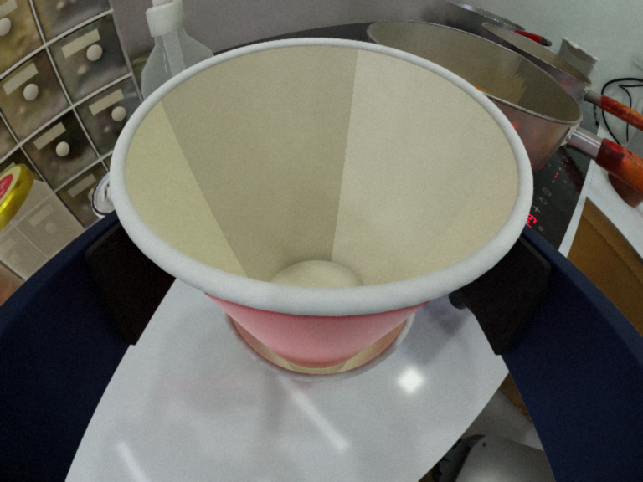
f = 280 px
sensor-to-red paper cup @ column 302, row 219 distance - 14.4 centimetres
point-to-point distance the red paper cup @ column 302, row 219–the spot at column 613, row 361 - 13.5 centimetres
the spot at column 498, row 425 → the spot at column 1, row 205 length - 143.3 centimetres
range to the spot at column 562, row 65 - 34.5 centimetres
the spot at column 1, row 205 depth (from camera) - 12.9 centimetres
